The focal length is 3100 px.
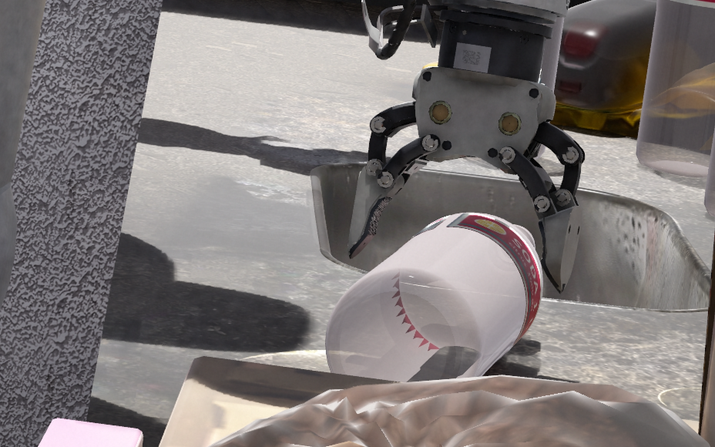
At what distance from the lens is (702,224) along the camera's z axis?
228.1 cm

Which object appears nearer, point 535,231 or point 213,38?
point 535,231

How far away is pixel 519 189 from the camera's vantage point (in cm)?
236.0

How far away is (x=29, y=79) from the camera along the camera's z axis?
1.926 metres

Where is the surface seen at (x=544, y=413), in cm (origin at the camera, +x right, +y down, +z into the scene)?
(7.7, 7.8, 127.5)

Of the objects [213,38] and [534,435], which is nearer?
[534,435]

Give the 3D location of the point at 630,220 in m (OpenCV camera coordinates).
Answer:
(0.206, -0.003, 2.340)

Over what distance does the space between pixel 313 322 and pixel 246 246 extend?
7.88 inches

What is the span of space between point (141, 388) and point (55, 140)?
1.782m

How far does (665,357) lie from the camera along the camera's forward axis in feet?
6.014

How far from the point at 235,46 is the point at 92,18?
48.9 centimetres

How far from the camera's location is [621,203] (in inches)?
92.39

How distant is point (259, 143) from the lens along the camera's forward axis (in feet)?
7.815

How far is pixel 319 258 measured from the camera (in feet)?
6.518

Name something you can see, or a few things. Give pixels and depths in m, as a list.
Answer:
- soda bottle (453, 270): 1.622 m

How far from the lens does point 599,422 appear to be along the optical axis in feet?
4.218

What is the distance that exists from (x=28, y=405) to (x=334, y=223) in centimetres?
116.2

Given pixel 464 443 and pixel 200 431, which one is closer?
pixel 464 443
